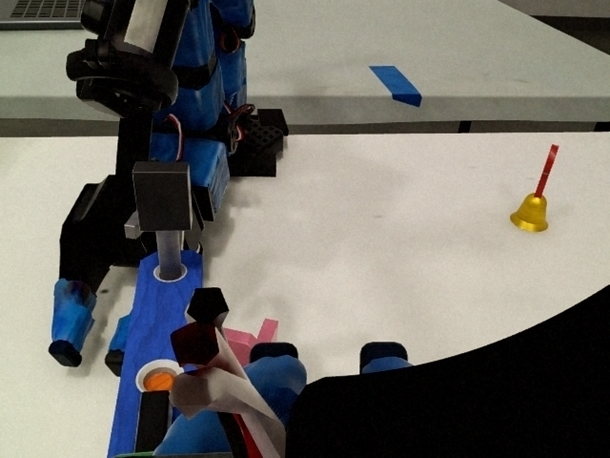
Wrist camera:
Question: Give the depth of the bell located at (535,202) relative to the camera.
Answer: Approx. 39.9 cm.

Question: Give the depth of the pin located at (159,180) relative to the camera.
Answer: Approx. 18.2 cm.

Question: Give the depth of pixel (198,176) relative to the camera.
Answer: Approx. 30.8 cm.

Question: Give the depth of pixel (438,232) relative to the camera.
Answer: Approx. 39.7 cm.

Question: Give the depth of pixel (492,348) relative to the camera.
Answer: Approx. 1.7 cm.

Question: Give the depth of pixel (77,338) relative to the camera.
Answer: Approx. 25.7 cm.

